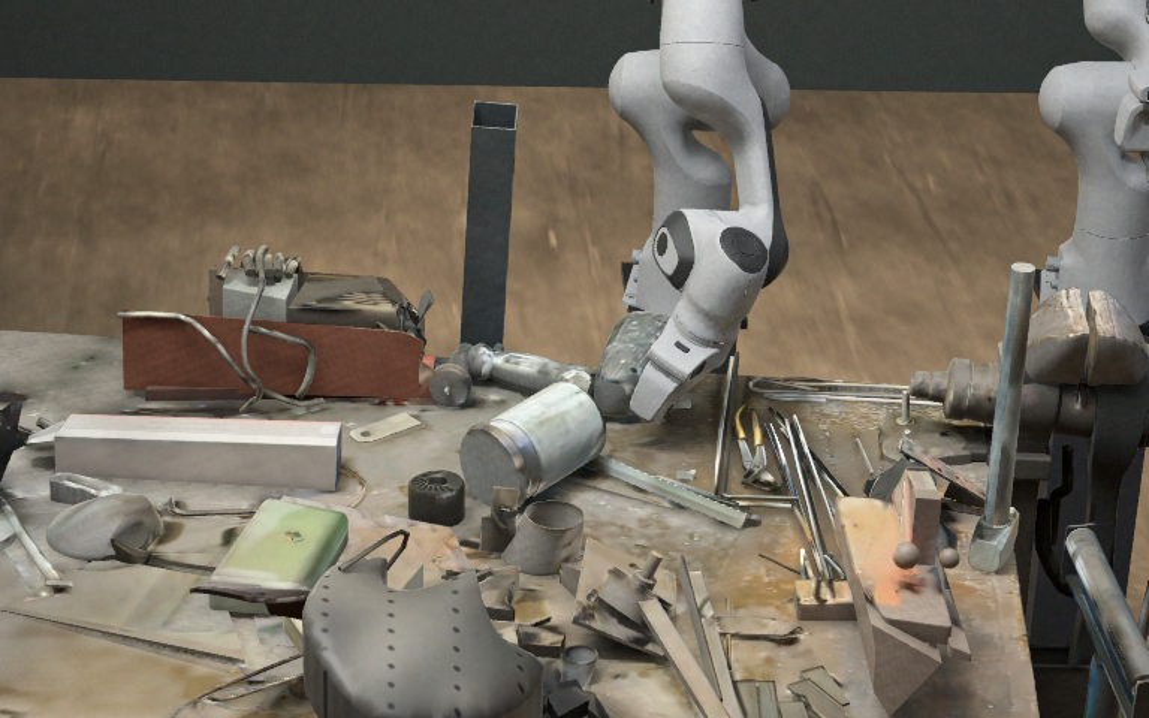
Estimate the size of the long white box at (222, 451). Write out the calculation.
Physical span ≈ 35.8 cm
Endpoints: (55, 446), (340, 456)
Apparent span = √((340 − 55)² + (456 − 446)²) = 285 px
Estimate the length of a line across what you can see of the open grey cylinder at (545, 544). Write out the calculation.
Physical span ≈ 10.1 cm
Endpoints: (530, 574), (568, 502)
Apparent span = √((568 − 530)² + (574 − 502)²) = 81 px
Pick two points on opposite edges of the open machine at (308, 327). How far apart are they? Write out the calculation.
Physical span ≈ 39.9 cm
Endpoints: (122, 332), (424, 324)
Apparent span = √((424 − 122)² + (332 − 324)²) = 302 px
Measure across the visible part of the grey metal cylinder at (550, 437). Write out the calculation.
Physical span ≈ 19.6 cm
Endpoints: (465, 481), (601, 412)
Apparent span = √((601 − 465)² + (481 − 412)²) = 153 px
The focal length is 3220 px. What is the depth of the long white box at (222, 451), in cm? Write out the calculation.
Distance from the camera = focal length × physical span / apparent span = 3220 × 35.8 / 285 = 404.5 cm
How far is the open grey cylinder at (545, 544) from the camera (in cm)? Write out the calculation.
Distance from the camera = focal length × physical span / apparent span = 3220 × 10.1 / 81 = 401.5 cm
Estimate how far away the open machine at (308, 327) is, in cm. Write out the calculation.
Distance from the camera = focal length × physical span / apparent span = 3220 × 39.9 / 302 = 425.4 cm
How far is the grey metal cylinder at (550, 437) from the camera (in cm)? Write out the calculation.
Distance from the camera = focal length × physical span / apparent span = 3220 × 19.6 / 153 = 412.5 cm
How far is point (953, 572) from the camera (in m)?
3.92
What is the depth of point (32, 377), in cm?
430.1
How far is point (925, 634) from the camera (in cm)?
357.2
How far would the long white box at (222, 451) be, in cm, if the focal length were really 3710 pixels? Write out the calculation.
Distance from the camera = focal length × physical span / apparent span = 3710 × 35.8 / 285 = 466.0 cm
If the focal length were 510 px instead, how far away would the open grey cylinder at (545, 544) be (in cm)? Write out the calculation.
Distance from the camera = focal length × physical span / apparent span = 510 × 10.1 / 81 = 63.6 cm
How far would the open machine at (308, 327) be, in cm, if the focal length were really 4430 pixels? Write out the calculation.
Distance from the camera = focal length × physical span / apparent span = 4430 × 39.9 / 302 = 585.3 cm
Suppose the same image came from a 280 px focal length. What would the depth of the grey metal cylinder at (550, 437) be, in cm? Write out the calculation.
Distance from the camera = focal length × physical span / apparent span = 280 × 19.6 / 153 = 35.9 cm
